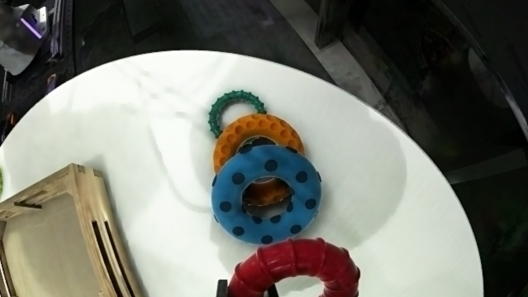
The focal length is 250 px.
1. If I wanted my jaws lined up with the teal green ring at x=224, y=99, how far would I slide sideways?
19 mm to the left
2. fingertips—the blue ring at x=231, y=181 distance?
approx. 85 mm
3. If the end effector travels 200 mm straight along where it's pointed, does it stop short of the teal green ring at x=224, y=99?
no
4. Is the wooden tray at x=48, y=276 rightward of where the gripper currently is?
no
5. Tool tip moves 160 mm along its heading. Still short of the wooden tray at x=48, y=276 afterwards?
no
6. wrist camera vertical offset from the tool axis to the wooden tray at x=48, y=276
92 mm down
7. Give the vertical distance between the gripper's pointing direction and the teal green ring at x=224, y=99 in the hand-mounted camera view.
155 mm up
